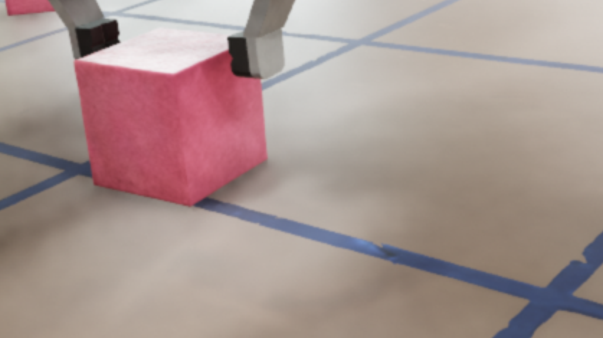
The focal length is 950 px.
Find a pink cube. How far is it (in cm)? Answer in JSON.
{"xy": [166, 91], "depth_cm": 38.8}
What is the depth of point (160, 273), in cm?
35.6
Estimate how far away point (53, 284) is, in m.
0.36
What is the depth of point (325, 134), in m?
0.47
